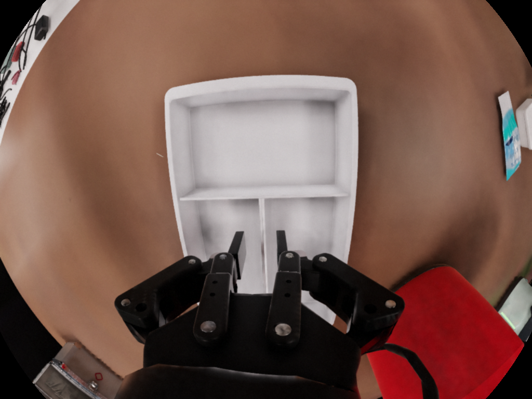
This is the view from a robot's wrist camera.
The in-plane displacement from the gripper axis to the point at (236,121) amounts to 2.2 centimeters to the left and 9.5 centimeters up.
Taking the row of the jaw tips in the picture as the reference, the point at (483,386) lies below it.
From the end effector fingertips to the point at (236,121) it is 10.2 centimeters.
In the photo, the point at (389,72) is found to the right of the gripper.
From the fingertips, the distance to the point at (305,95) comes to 12.2 centimeters.
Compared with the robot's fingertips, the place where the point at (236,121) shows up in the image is higher.
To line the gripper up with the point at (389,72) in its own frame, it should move 12.3 centimeters to the right and 15.5 centimeters up.
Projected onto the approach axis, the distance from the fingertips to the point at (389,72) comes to 3.0 centimeters.
